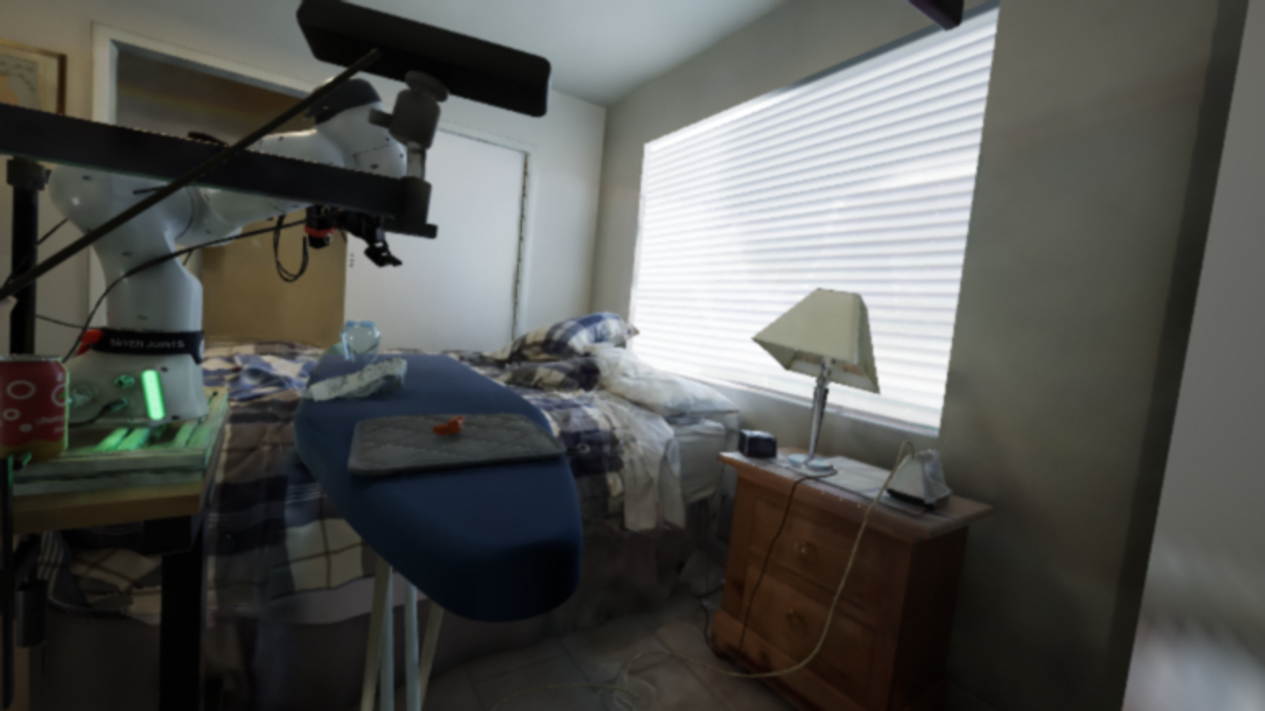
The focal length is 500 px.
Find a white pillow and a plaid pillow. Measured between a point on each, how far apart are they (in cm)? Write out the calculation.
White pillow: at (661, 397), depth ≈ 187.9 cm
Plaid pillow: at (574, 339), depth ≈ 264.0 cm
Difference across the image ≈ 47.7 cm
Depth difference = 264.0 − 187.9 = 76.1 cm
Straight-line distance = √(difference across the image² + depth difference²) = √(47.7² + 76.1²) = 89.8 cm
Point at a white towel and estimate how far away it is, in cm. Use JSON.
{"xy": [386, 382], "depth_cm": 82.9}
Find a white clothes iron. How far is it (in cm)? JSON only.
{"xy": [913, 476], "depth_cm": 124.8}
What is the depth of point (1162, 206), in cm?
115.8
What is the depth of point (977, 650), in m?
1.436
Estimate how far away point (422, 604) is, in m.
1.416
